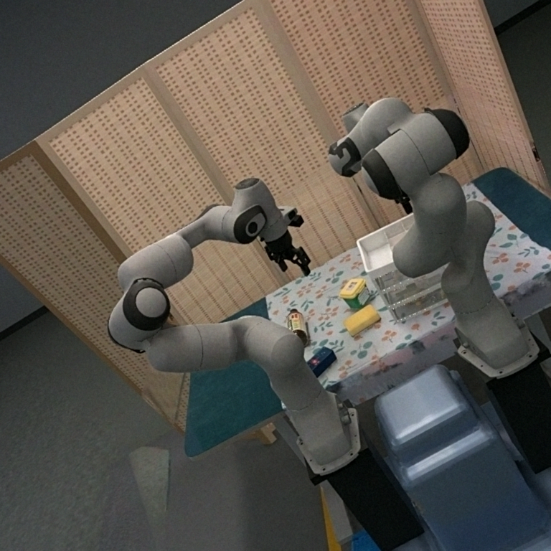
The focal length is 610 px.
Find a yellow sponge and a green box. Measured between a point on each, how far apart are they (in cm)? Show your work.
Yellow sponge: at (359, 323), depth ~ 195.2 cm
Green box: at (354, 304), depth ~ 206.4 cm
Offset across the image ~ 5.7 cm
Depth offset = 206.4 - 195.2 = 11.2 cm
Straight-line distance = sqrt(offset across the image**2 + depth offset**2) = sqrt(5.7**2 + 11.2**2) = 12.6 cm
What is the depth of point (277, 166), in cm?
249.4
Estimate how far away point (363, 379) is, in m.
1.832
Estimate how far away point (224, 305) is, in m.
2.649
